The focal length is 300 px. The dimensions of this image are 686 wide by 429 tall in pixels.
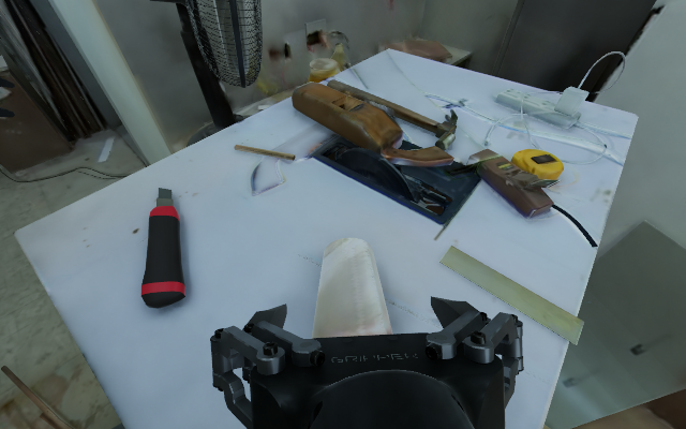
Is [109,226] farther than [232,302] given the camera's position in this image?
Yes

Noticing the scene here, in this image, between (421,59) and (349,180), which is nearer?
(349,180)

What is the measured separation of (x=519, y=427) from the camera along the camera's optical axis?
25.0cm

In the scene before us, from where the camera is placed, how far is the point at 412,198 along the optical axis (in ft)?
1.460

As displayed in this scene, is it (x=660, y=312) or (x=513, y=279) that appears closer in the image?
(x=513, y=279)

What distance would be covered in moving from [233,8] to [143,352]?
0.484 m

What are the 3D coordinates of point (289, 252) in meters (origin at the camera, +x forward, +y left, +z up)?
(0.373, 0.067, -0.048)

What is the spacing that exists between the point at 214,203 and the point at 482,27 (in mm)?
1393

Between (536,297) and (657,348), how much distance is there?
86.2 centimetres

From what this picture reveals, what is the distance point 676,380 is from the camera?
0.785 m

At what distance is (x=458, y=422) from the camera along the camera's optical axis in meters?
0.069

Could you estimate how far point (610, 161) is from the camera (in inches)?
19.52

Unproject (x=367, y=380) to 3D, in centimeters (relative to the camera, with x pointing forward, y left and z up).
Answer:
(8.0, -0.7, -4.5)

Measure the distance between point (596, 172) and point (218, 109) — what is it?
0.795 m

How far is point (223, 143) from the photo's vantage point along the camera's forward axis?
538 mm

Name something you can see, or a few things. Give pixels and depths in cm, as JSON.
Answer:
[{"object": "white power strip", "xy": [513, 100], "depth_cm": 60.5}, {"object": "brown wooden hand plane", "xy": [315, 105], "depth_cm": 54.9}, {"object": "small brown block plane", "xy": [533, 198], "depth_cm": 40.4}]

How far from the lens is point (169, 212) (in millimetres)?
392

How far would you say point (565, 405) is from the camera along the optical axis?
90.0cm
